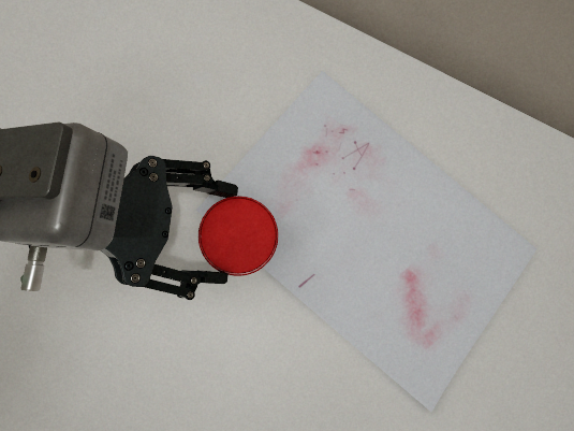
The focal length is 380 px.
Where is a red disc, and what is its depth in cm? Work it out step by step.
Pixel: (238, 236)
Endpoints: (198, 235), (277, 235)
Size in the image = 277 - 198 = 79 px
Physical size ≈ 6.4 cm
Distance = focal length × physical size / size in the image = 380 × 6.4 / 79 = 30.8 cm
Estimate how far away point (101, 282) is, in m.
0.360
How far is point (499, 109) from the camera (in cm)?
42.9
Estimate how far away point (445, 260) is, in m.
0.393
